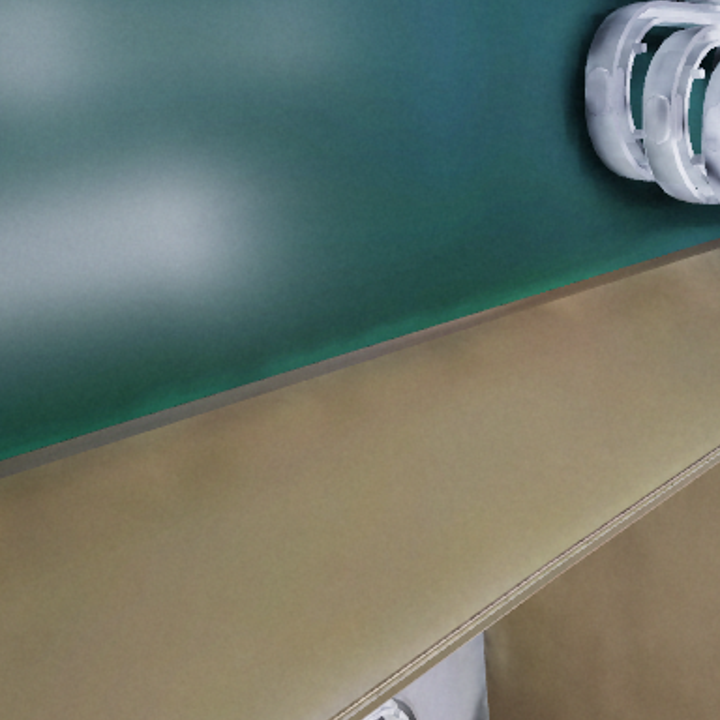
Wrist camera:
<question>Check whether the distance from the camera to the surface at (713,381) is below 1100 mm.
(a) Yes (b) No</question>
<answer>(a)</answer>
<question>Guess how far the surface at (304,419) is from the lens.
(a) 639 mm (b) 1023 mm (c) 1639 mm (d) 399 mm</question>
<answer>(d)</answer>
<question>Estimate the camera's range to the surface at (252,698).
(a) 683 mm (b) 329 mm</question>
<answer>(b)</answer>
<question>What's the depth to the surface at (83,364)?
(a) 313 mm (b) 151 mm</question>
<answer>(a)</answer>
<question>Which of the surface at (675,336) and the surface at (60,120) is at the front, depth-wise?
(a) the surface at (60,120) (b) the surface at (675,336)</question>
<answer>(a)</answer>
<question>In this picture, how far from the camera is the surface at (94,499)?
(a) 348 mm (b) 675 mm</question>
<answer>(a)</answer>
